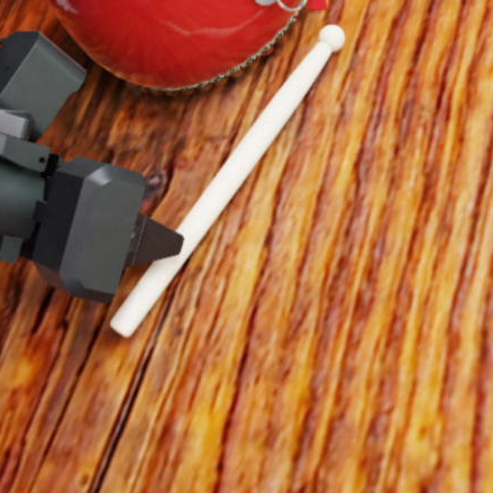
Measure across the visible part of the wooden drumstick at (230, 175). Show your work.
True size ≈ 22.4 cm
Opposite edges: (117, 332), (339, 27)
Size in pixels = √((339 - 117)² + (332 - 27)²) = 377 px
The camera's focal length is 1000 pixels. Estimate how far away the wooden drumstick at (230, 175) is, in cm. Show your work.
Depth = focal length × true size / size in pixels = 1000 × 22.4 / 377 = 59.4 cm
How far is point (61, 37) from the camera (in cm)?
76.6
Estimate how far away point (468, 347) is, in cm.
46.7
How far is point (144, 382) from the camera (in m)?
0.551
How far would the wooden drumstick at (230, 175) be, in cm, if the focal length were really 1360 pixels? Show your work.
Depth = focal length × true size / size in pixels = 1360 × 22.4 / 377 = 80.8 cm
